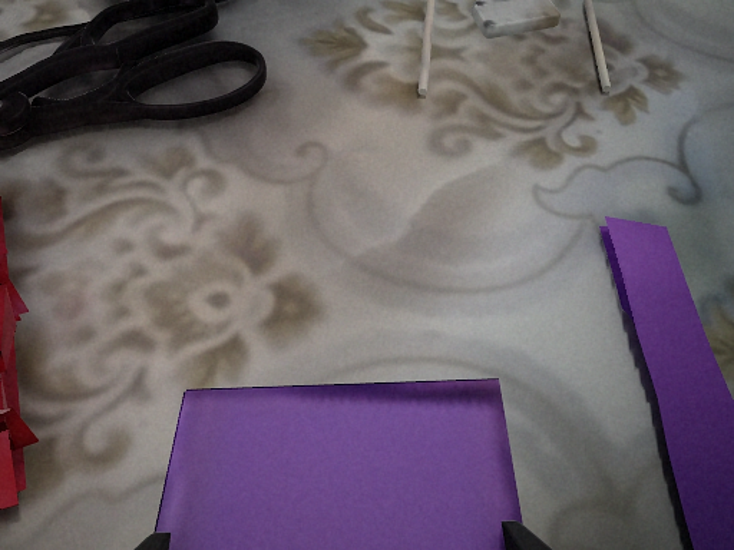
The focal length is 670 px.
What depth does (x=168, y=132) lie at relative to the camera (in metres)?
0.28

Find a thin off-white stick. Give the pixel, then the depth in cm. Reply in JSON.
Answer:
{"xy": [595, 39], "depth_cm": 33.3}

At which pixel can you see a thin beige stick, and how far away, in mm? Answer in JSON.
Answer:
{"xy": [427, 43], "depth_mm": 325}

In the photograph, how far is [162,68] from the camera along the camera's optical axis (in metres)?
0.30

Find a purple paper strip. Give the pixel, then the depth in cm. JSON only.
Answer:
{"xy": [657, 292], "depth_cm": 23.7}

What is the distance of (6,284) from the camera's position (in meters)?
0.20

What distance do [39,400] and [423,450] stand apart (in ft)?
0.48

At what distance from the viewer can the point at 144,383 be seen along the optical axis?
21.2 centimetres

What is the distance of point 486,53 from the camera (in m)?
0.33

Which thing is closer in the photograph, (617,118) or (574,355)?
(574,355)

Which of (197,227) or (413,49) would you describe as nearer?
(197,227)

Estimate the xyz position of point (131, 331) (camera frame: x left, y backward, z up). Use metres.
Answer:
(0.078, -0.223, -0.019)

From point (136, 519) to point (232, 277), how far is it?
0.09 meters

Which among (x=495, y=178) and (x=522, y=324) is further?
(x=495, y=178)

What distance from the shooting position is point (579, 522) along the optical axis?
7.49 inches

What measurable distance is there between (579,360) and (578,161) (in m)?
0.10

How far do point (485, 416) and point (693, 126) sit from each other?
0.795 ft

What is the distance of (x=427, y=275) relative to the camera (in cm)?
24.2

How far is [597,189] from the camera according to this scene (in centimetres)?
27.3

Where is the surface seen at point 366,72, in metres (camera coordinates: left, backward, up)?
(0.000, -0.316, 0.095)

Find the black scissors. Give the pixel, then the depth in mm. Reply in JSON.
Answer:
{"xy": [91, 112], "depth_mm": 277}
